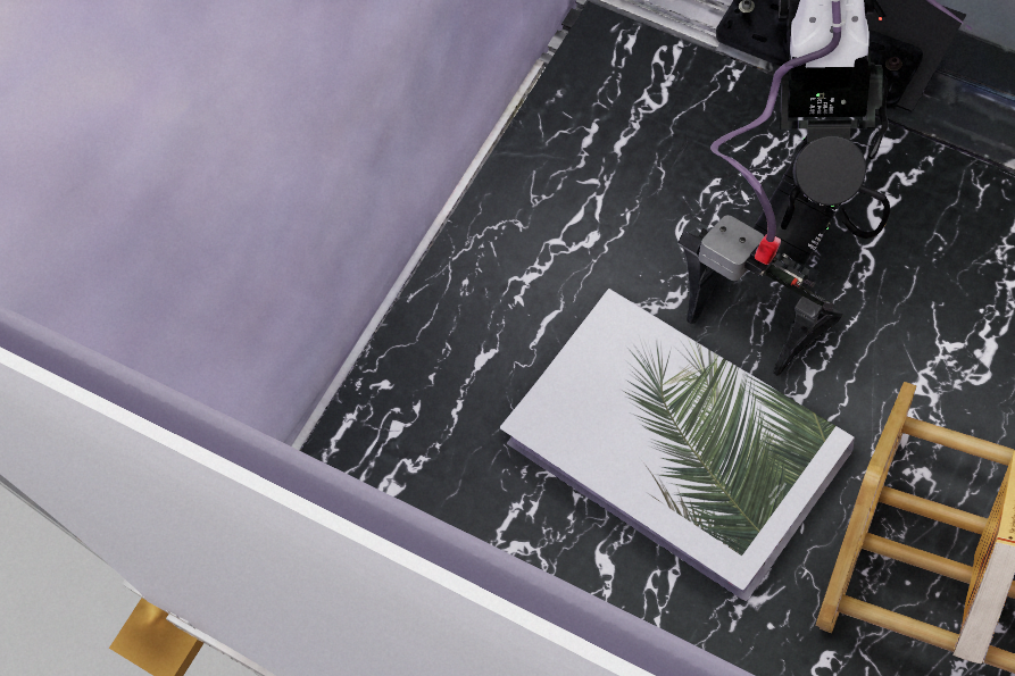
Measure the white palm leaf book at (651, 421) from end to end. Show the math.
Physical span ≈ 27.5 cm
Endpoints: (554, 357), (802, 521)
Apparent span = √((802 - 554)² + (521 - 357)²) = 297 px
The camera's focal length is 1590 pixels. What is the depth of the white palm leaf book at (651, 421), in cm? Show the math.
Distance = focal length · physical span / apparent span = 1590 · 27.5 / 297 = 147.2 cm
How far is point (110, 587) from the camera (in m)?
2.368
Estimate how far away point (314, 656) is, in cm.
116.6
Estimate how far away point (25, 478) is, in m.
1.125
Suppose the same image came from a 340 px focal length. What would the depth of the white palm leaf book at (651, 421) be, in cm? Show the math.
Distance = focal length · physical span / apparent span = 340 · 27.5 / 297 = 31.5 cm
